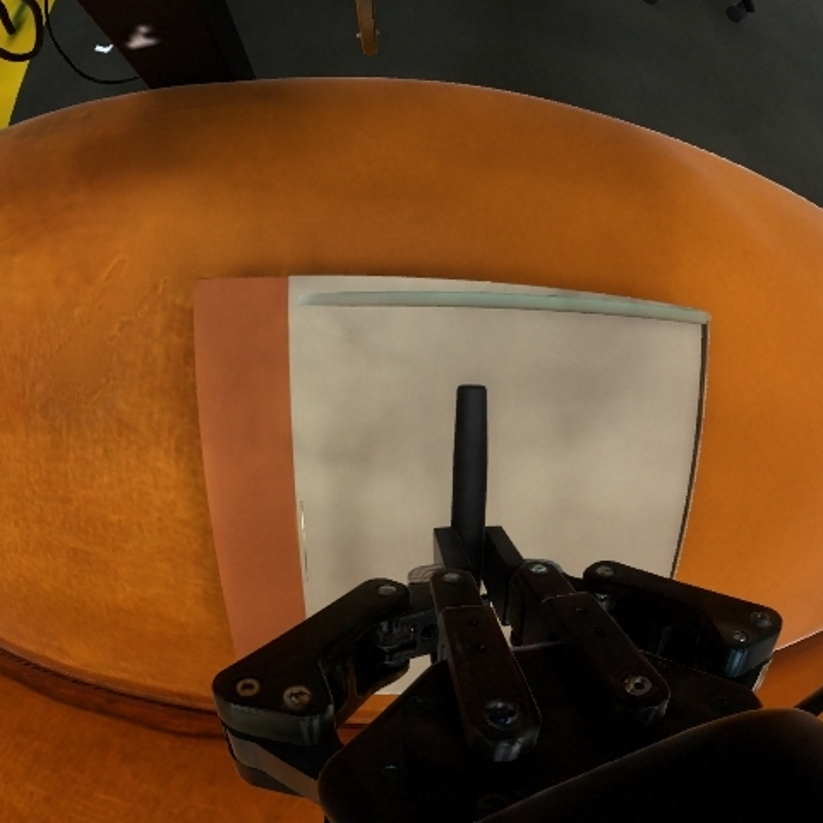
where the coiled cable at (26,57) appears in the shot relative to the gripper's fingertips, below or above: Above.
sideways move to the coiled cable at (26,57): 25.7 cm to the left.
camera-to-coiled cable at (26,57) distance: 15.4 cm.
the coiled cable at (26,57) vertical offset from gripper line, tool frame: 27.6 cm up.
